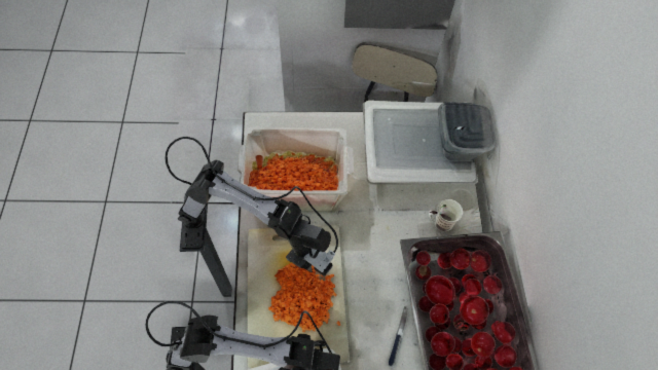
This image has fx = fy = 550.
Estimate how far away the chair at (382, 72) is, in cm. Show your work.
Real size: about 36.6 cm
Endpoints: (354, 73), (436, 71)
Apparent size = sqrt((436 - 354)^2 + (73 - 71)^2) = 82 px
Depth = focal length * real size / apparent size = 550 * 36.6 / 82 = 245.5 cm
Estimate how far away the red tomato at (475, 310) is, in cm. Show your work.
Real size: about 8.5 cm
Endpoints: (459, 310), (489, 310)
Apparent size = 489 - 459 = 30 px
Depth = focal length * real size / apparent size = 550 * 8.5 / 30 = 155.8 cm
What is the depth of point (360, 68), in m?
2.413
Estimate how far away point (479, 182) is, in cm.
205.7
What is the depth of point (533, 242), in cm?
157.8
